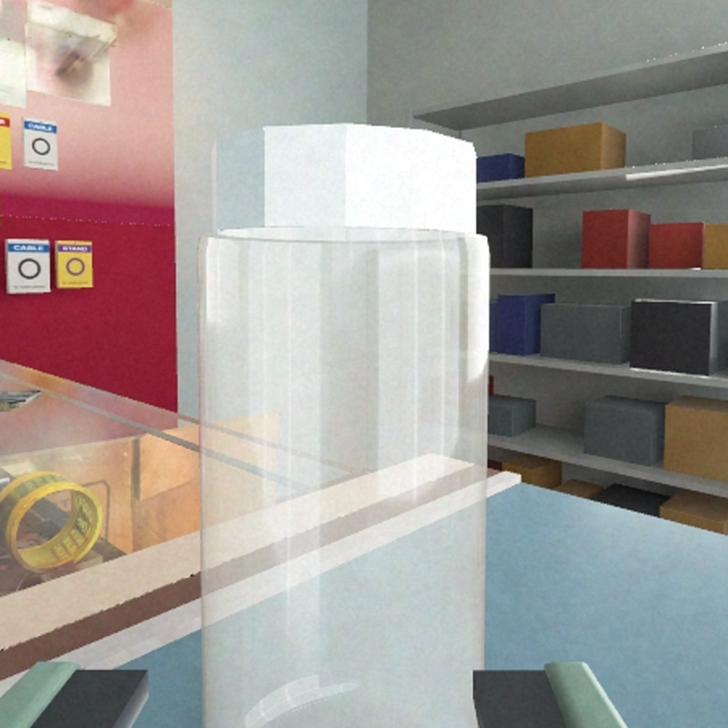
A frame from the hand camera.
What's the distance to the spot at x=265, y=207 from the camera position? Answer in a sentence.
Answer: Judging by eye, the spot at x=265, y=207 is 0.115 meters from the camera.
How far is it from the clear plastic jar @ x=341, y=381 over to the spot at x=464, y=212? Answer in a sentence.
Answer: Taking depth into account, the clear plastic jar @ x=341, y=381 and the spot at x=464, y=212 are 0.044 meters apart.
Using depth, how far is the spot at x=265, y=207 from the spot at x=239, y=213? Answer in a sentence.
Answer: From the spot at x=265, y=207 to the spot at x=239, y=213 it is 0.008 meters.
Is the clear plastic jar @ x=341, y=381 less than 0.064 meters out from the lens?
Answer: no
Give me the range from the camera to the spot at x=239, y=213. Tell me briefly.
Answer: The depth of the spot at x=239, y=213 is 0.121 meters.
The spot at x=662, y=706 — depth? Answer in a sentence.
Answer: From the viewpoint of this photo, the spot at x=662, y=706 is 0.191 meters away.
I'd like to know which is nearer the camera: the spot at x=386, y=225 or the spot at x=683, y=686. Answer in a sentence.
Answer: Of the spot at x=683, y=686 and the spot at x=386, y=225, the one nearer the lens is the spot at x=386, y=225.
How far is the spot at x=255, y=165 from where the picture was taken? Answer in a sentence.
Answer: The distance from the camera to the spot at x=255, y=165 is 0.116 meters.
